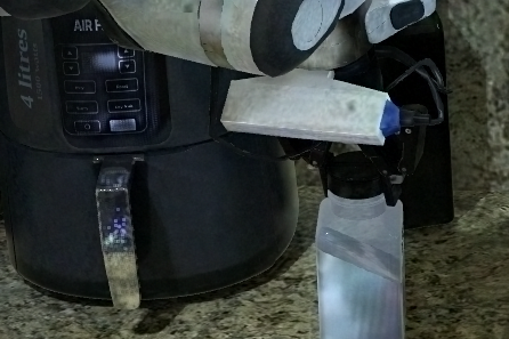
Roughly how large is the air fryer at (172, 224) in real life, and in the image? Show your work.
Physical span ≈ 24.8 cm
Endpoints: (11, 221), (270, 226)
Apparent span = √((270 − 11)² + (226 − 221)²) = 259 px
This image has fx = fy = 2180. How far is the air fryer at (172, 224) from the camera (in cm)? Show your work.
Distance = focal length × physical span / apparent span = 2180 × 24.8 / 259 = 208.7 cm
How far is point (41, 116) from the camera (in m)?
2.00
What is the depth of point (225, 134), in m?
2.02
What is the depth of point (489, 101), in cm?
221.1
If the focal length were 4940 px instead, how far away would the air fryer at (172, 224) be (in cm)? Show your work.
Distance = focal length × physical span / apparent span = 4940 × 24.8 / 259 = 473.0 cm
